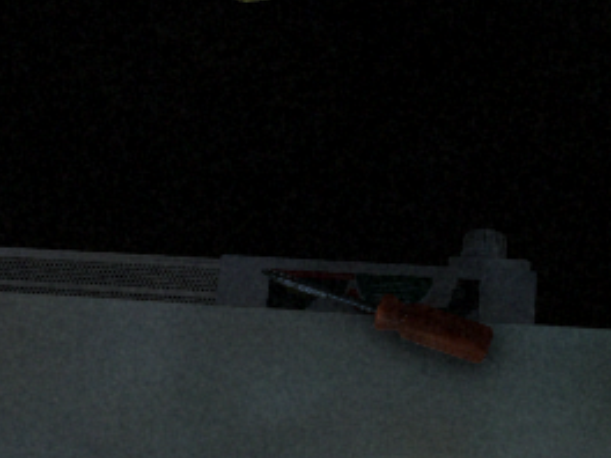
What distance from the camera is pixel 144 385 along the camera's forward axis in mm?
918

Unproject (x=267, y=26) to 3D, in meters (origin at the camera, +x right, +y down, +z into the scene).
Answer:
(-0.067, -0.342, 1.976)

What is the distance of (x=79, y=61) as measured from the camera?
1.99 metres

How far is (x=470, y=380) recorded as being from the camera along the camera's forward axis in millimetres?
891

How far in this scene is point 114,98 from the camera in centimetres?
195.2

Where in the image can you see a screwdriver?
(417, 327)

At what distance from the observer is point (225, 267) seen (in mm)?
1135

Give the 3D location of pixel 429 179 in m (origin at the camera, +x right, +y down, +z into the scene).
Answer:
(0.191, -0.076, 1.825)

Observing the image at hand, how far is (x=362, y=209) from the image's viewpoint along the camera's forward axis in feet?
5.96

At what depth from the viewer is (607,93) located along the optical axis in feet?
6.08

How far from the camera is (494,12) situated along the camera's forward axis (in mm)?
1872
